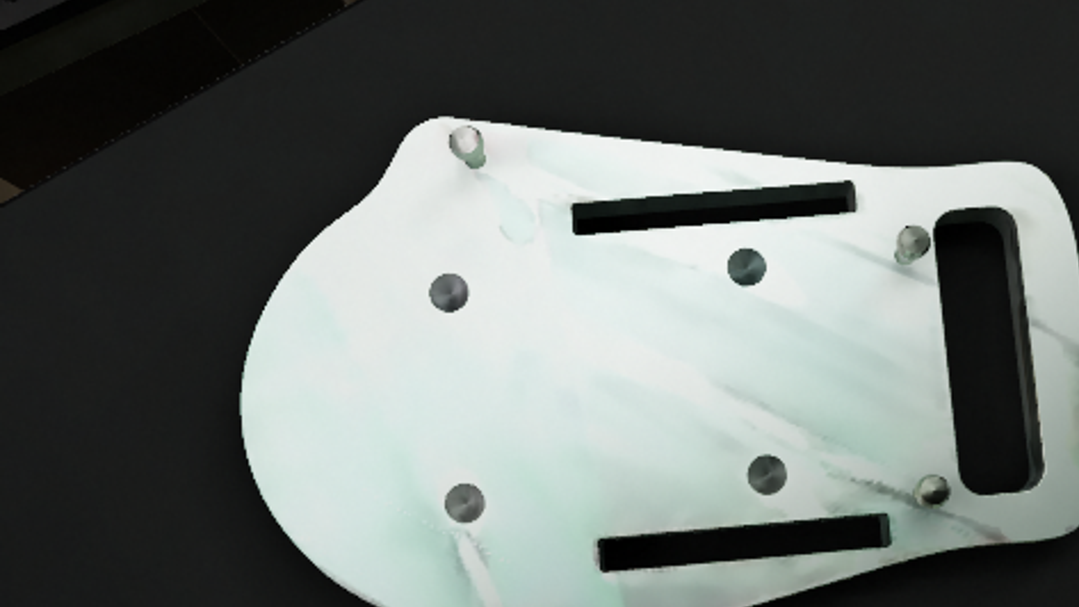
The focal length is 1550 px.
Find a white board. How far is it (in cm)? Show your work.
Location: (436, 425)
Edge pixels: (246, 459), (1076, 241)
Apparent size = √((1076 - 246)² + (459 - 241)²) = 858 px
Real size ≈ 28.4 cm
Distance from the camera = focal length · real size / apparent size = 1550 · 28.4 / 858 = 51.3 cm
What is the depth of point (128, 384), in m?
0.532
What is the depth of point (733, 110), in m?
0.548
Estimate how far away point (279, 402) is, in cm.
51.0
